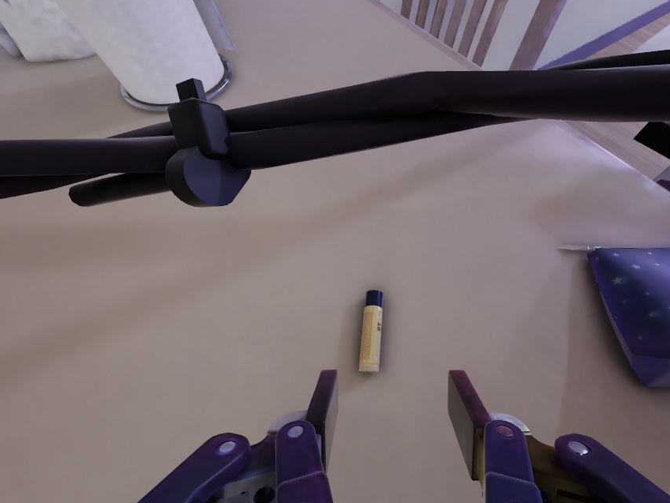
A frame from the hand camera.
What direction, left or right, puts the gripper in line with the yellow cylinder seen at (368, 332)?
The yellow cylinder seen at (368, 332) is positioned to the gripper's left.

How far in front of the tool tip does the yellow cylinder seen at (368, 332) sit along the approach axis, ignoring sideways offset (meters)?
Projected onto the approach axis, the distance from the fingertips to the yellow cylinder seen at (368, 332) comes to 0.108 meters.

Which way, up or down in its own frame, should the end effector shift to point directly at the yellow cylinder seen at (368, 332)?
To aim directly at the yellow cylinder seen at (368, 332), the end effector must shift, in its own frame, down.

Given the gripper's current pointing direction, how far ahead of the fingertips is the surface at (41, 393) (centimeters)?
The remaining forward travel before the fingers are even with the surface at (41, 393) is 9.2 centimeters.

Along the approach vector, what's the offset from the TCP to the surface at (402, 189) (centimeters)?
The forward distance from the fingertips along the gripper's pointing direction to the surface at (402, 189) is 22.0 centimeters.

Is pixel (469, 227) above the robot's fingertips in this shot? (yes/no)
Yes.

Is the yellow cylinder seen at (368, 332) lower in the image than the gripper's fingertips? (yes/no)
No.

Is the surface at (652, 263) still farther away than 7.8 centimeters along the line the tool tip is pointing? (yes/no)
yes

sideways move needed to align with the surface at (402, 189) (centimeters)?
The horizontal offset in the image from the tool tip to the surface at (402, 189) is 2.2 centimeters to the right.

